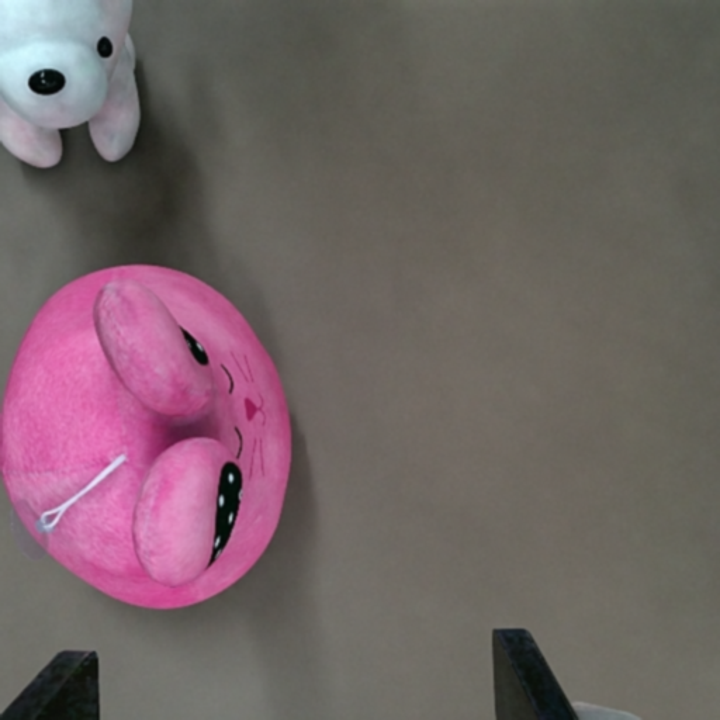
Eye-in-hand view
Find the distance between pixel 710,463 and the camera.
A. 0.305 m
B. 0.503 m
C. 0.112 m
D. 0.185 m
B. 0.503 m

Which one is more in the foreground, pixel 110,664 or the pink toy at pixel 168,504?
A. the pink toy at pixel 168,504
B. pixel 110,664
A. the pink toy at pixel 168,504

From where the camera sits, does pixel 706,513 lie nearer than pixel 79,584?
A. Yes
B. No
B. No

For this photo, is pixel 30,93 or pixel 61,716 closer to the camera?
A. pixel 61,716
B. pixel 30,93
A. pixel 61,716

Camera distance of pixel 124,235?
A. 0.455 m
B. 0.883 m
A. 0.455 m

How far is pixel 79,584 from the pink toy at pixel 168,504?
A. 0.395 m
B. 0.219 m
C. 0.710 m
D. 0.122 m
B. 0.219 m

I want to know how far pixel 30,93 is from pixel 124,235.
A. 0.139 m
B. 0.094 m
A. 0.139 m

